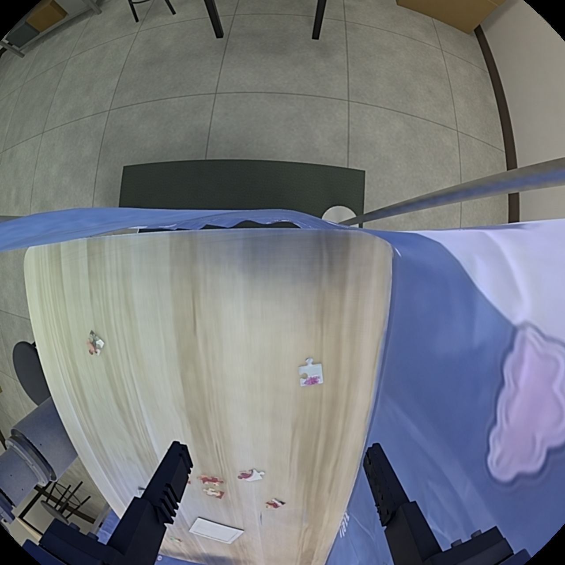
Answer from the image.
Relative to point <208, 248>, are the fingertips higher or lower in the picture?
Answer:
lower
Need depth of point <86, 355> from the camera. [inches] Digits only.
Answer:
12.3
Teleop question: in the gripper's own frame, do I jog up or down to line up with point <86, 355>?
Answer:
down
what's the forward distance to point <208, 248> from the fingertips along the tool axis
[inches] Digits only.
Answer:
8.4
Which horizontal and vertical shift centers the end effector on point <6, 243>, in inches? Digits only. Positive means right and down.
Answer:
(-9.6, -4.2)
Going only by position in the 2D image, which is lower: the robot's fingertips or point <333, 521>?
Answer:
point <333, 521>
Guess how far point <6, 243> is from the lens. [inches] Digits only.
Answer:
5.1
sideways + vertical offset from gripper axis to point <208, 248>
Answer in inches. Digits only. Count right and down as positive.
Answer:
(-3.3, -3.2)
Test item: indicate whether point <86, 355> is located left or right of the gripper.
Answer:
left
